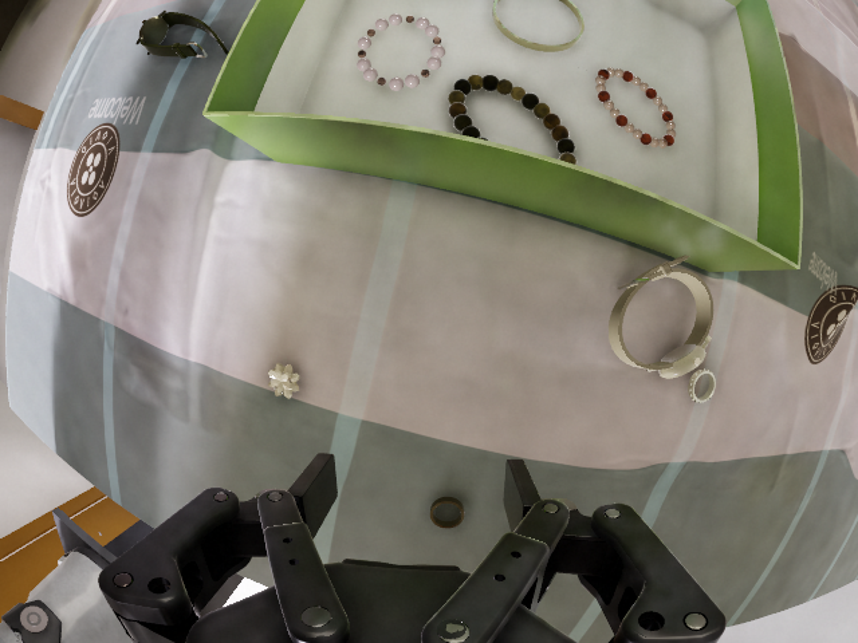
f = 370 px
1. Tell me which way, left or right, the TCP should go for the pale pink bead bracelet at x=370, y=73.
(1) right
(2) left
2
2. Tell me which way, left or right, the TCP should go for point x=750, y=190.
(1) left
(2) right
2
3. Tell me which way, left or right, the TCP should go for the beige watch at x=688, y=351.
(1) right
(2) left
1
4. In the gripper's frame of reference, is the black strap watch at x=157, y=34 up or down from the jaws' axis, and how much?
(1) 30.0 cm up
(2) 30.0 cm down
1
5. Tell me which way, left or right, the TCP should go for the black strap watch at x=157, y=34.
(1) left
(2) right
1
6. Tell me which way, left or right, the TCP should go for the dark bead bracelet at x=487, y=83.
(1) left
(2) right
2
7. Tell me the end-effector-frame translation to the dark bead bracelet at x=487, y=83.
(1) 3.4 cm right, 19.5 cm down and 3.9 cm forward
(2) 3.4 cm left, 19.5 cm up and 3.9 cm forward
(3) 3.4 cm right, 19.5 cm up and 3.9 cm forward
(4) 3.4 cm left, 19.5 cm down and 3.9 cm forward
3
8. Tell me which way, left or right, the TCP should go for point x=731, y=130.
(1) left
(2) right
2
